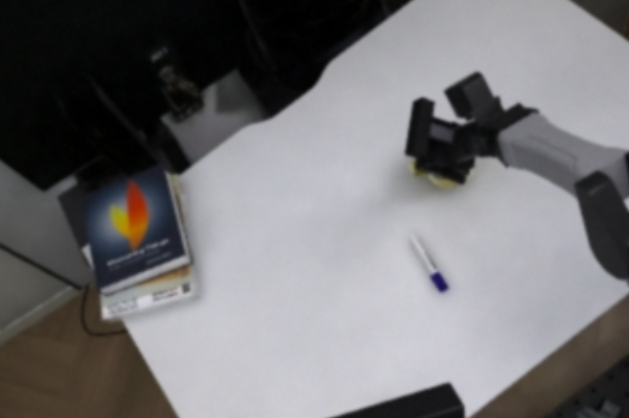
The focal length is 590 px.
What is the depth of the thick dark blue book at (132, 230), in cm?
126.5
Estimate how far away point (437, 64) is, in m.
1.302
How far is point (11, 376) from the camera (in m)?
2.124
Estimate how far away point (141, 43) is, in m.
1.438
